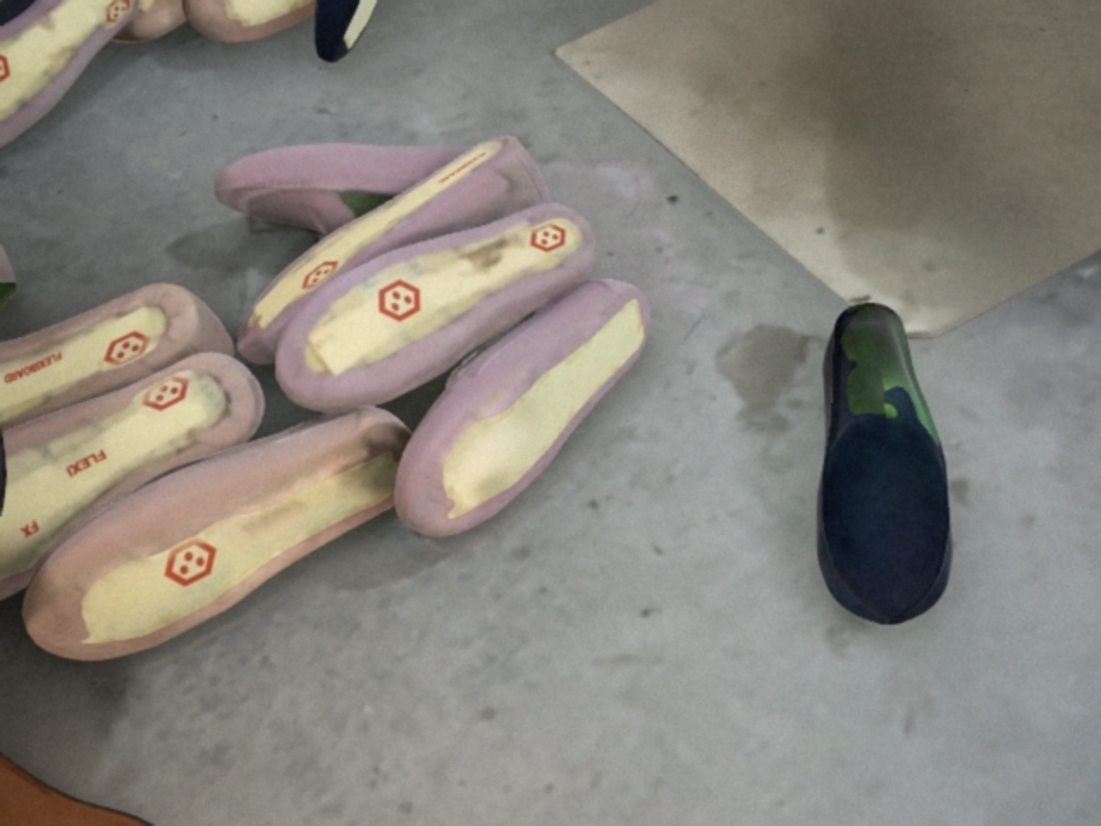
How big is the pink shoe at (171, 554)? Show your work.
Actual span ≈ 25.2 cm
Edge pixels: (32, 638), (398, 418)
Apparent span = √((398 - 32)² + (638 - 418)²) = 427 px
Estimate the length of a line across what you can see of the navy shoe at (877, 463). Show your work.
Actual span ≈ 7.5 cm
Edge pixels: (824, 463), (945, 463)
Apparent span = 945 - 824 = 121 px
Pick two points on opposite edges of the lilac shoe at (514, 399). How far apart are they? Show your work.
Actual span ≈ 8.8 cm
Edge pixels: (466, 359), (564, 442)
Apparent span = √((564 - 466)² + (442 - 359)²) = 128 px
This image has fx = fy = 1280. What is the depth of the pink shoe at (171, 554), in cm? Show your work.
Distance = focal length · actual span / apparent span = 1280 · 25.2 / 427 = 75.5 cm
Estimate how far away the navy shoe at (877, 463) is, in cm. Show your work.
Distance = focal length · actual span / apparent span = 1280 · 7.5 / 121 = 79.3 cm
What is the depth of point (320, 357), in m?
0.835
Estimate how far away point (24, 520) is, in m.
0.788
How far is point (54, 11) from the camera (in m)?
1.122
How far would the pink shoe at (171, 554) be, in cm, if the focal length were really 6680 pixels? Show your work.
Distance = focal length · actual span / apparent span = 6680 · 25.2 / 427 = 394.2 cm
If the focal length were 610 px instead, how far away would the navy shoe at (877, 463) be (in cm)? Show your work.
Distance = focal length · actual span / apparent span = 610 · 7.5 / 121 = 37.8 cm
